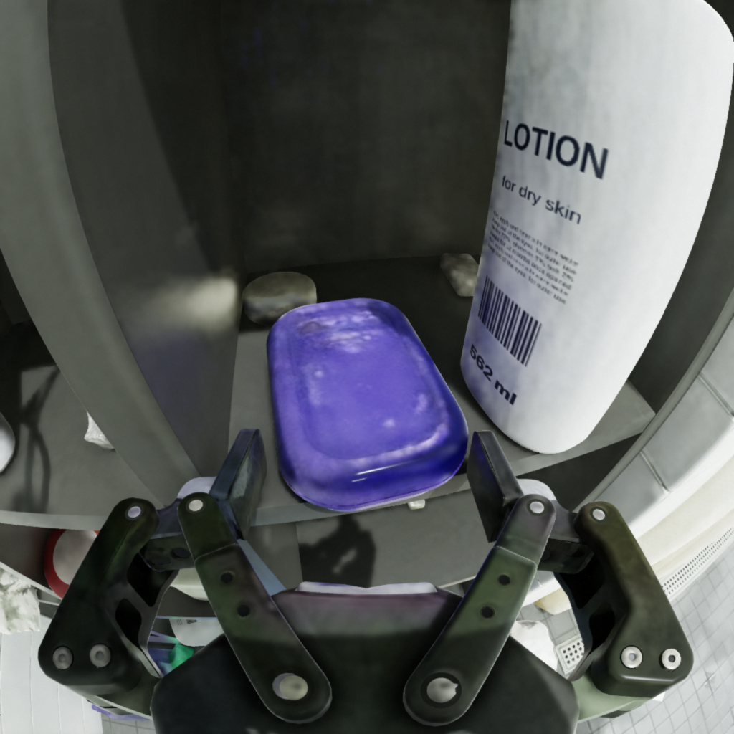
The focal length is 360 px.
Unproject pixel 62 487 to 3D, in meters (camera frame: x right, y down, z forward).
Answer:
(-0.147, 0.058, 0.123)

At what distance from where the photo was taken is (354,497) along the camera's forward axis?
109 mm

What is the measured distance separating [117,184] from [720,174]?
0.752 ft

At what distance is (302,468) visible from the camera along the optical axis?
0.363ft

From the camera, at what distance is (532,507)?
0.09 meters

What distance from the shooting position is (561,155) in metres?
0.08

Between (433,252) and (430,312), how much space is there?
0.290 feet

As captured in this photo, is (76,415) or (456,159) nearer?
(76,415)

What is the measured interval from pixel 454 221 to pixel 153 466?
0.27 meters

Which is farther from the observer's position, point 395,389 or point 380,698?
point 395,389

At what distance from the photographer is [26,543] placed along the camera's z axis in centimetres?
19.5

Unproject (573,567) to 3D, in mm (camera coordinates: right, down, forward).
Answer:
(60, 58, 82)

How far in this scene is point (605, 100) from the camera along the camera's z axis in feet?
0.20

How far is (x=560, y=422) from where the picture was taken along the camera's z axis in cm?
12.8

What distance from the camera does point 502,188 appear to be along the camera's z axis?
0.11 metres

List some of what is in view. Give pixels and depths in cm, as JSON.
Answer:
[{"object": "purple container", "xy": [406, 494], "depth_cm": 11.6}]

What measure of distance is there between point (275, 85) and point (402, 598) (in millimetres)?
265
